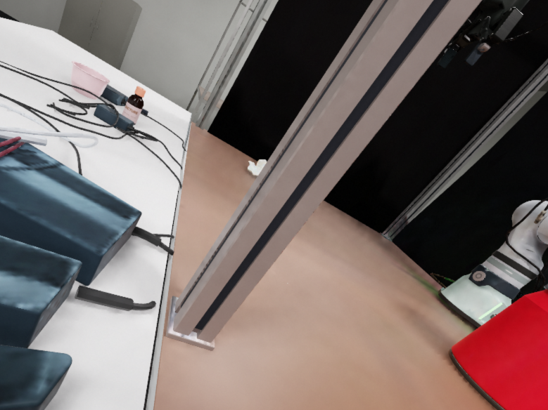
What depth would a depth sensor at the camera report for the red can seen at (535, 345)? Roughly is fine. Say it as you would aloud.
twenty-three inches
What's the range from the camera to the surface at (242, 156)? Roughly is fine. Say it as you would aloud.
fifty-three inches
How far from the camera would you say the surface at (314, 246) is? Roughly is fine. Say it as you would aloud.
thirty-two inches
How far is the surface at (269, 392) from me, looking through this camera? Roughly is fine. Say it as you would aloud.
eleven inches
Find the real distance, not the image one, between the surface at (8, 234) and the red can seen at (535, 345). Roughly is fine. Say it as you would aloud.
thirty inches
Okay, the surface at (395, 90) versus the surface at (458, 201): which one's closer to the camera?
the surface at (395, 90)
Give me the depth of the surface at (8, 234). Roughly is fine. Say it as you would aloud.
eight inches
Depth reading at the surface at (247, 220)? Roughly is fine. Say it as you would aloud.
nine inches
